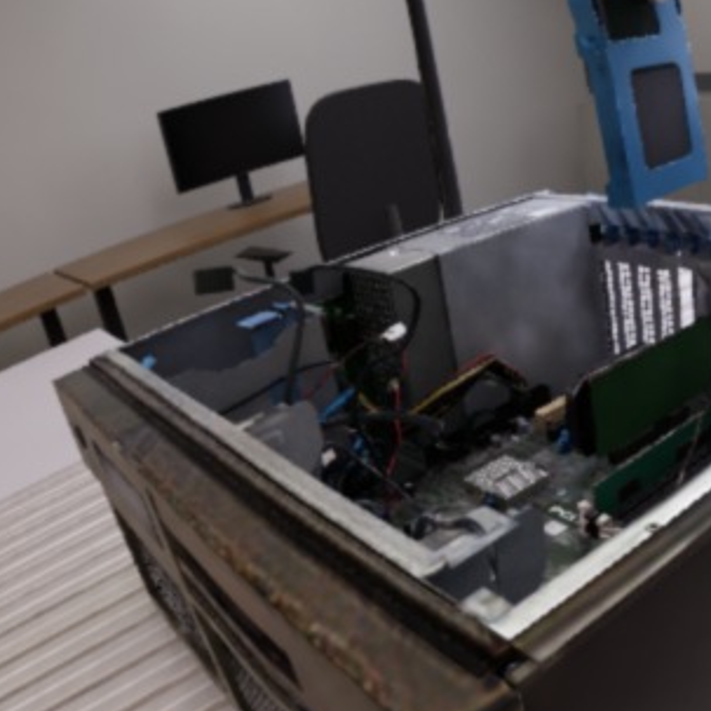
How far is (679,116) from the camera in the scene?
20.17 inches

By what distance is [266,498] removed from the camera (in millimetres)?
273

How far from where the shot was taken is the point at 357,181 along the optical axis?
2.191 meters

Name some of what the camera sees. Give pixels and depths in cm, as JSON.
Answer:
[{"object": "drive caddy", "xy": [660, 125], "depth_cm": 49.9}]

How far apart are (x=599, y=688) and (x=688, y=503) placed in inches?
2.50

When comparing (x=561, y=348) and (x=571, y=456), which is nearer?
(x=571, y=456)

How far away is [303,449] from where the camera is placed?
372 millimetres

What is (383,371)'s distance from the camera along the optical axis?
592 millimetres

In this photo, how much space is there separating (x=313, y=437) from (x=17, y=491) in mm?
552

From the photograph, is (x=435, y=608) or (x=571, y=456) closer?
(x=435, y=608)

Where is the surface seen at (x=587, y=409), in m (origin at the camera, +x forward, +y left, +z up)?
(0.490, -0.151, -0.033)

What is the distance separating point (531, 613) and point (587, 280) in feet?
1.659

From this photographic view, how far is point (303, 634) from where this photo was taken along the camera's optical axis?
7.91 inches

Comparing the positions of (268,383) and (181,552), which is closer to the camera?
(181,552)

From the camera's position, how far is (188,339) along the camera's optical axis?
54.2 centimetres

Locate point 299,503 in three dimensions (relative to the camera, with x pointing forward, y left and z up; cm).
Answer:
(26.9, 2.0, -5.1)

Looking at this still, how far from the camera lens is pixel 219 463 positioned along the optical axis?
31.3 cm

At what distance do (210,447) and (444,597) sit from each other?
0.505ft
